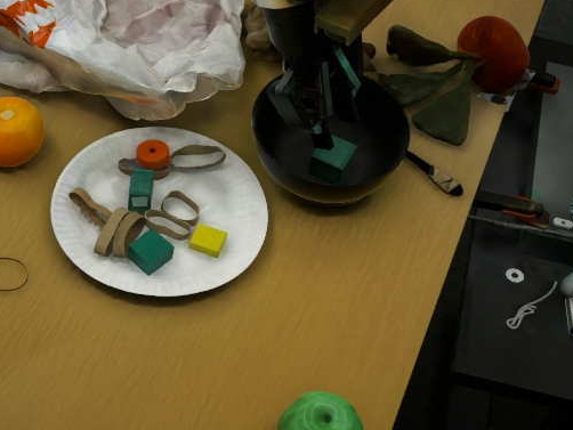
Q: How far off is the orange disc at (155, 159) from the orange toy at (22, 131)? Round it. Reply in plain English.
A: The distance separating the orange toy at (22, 131) and the orange disc at (155, 159) is roughly 14 cm.
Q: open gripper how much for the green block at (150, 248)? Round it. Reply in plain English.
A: A grasp on the green block at (150, 248) requires a jaw opening of about 4 cm.
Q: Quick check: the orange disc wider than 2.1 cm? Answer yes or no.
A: Yes
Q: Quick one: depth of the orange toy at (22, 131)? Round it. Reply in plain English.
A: The camera is separated from the orange toy at (22, 131) by 139 cm.
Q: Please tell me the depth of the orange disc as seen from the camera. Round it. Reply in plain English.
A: The orange disc is at a depth of 142 cm.
